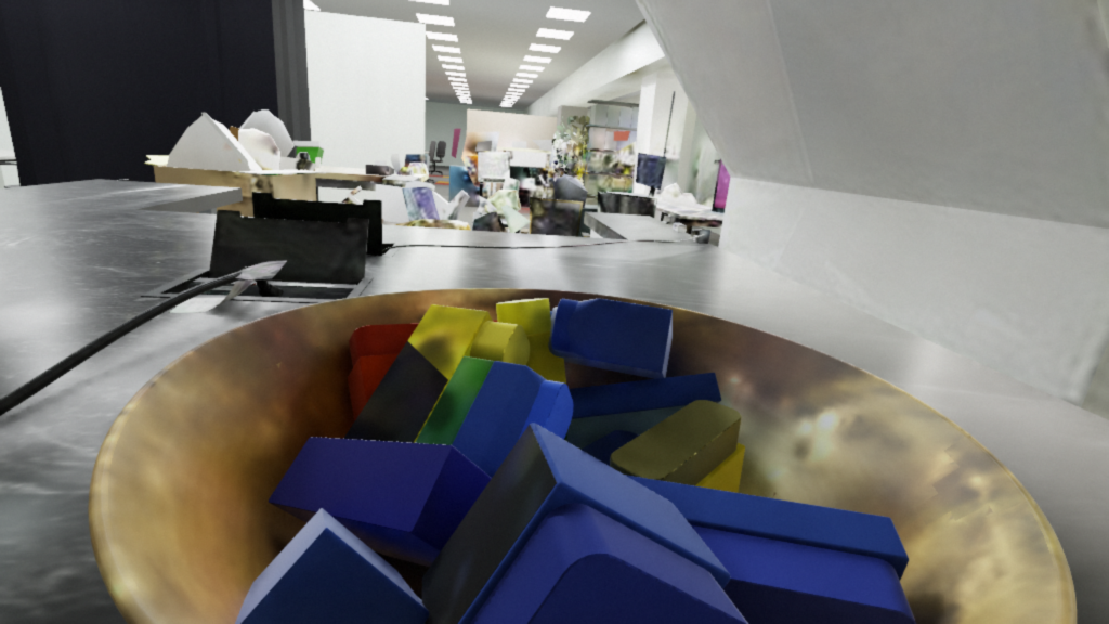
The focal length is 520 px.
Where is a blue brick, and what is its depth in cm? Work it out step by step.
Position in the image: (644, 328)
Opposite edges: (551, 326), (671, 345)
Apparent size = √((671 - 551)² + (345 - 326)²) = 121 px
True size ≈ 6.5 cm
Distance = focal length × true size / apparent size = 520 × 6.5 / 121 = 27.9 cm
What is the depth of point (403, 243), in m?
0.984
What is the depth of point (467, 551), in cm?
15.3
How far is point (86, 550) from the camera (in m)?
0.242
